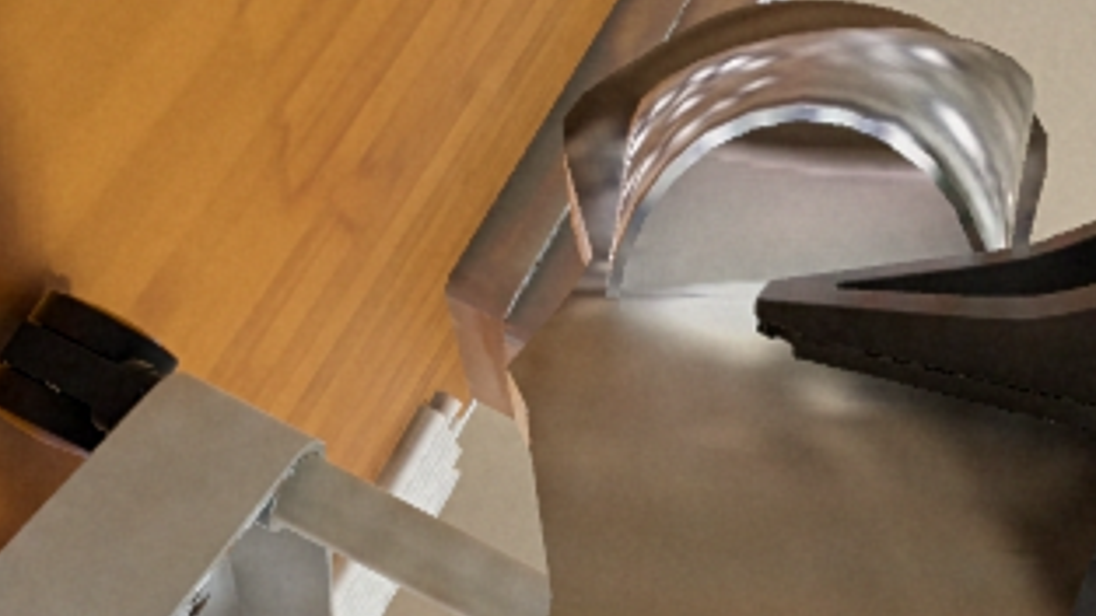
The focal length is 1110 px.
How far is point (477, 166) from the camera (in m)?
0.512
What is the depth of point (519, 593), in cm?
22.3
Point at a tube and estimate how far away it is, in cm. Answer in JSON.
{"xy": [393, 544], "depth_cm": 22.5}
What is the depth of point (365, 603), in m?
0.625
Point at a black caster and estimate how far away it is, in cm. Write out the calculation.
Position in the image: (57, 400)
Edge pixels: (31, 435), (122, 315)
Size in pixels = √((122 − 31)² + (435 − 315)²) = 151 px
True size ≈ 3.1 cm
Distance from the camera = focal length × true size ÷ size in pixels = 1110 × 3.1 ÷ 151 = 22.8 cm
